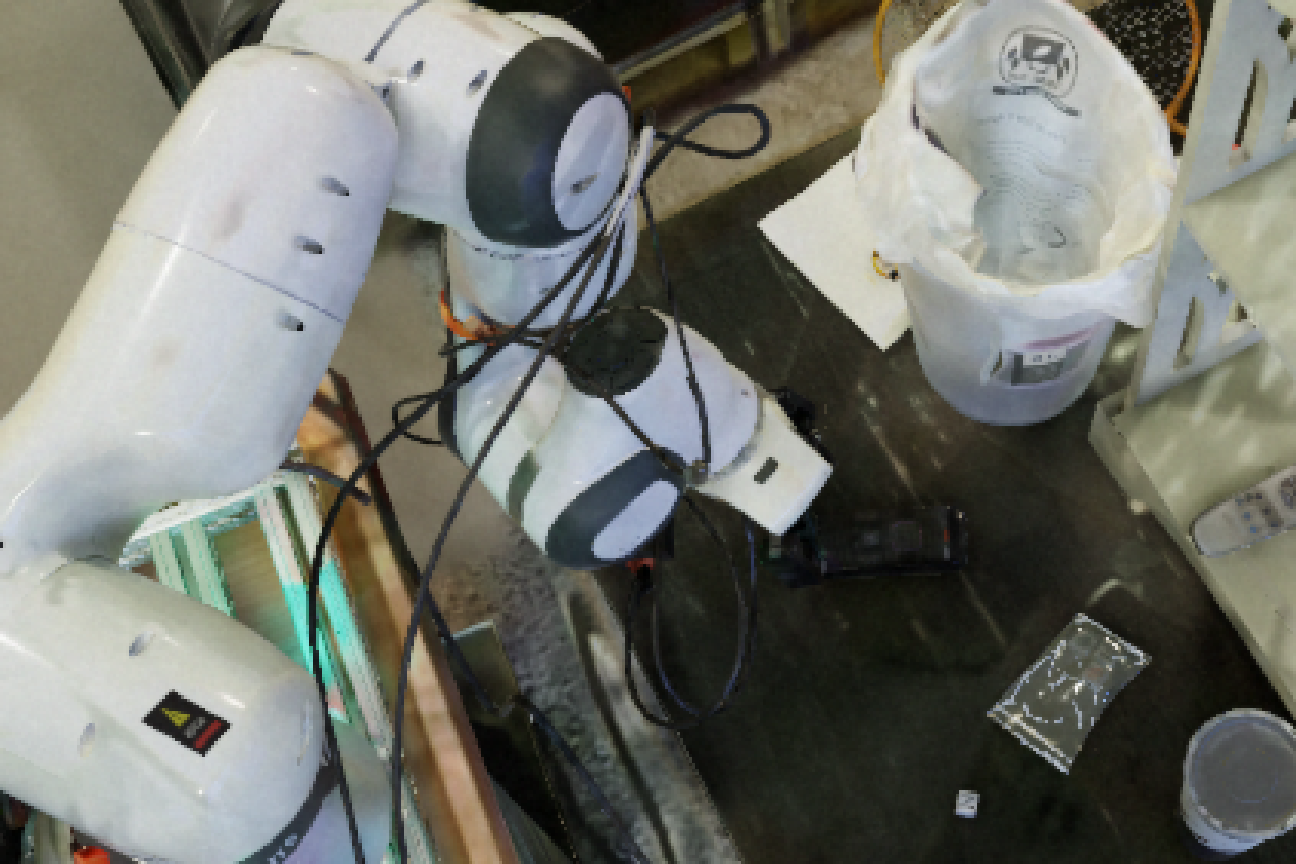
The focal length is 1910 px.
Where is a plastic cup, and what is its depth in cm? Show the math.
Position in the image: (1254, 758)
Opposite edges: (1245, 708), (1245, 848)
Apparent span = 848 − 708 = 140 px
Actual span ≈ 9.6 cm
Distance from the camera = focal length × actual span ÷ apparent span = 1910 × 9.6 ÷ 140 = 131.0 cm
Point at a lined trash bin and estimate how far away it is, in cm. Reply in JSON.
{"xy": [972, 166], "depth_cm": 150.9}
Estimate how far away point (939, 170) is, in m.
1.346
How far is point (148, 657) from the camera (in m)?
0.795
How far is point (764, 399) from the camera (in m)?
1.326
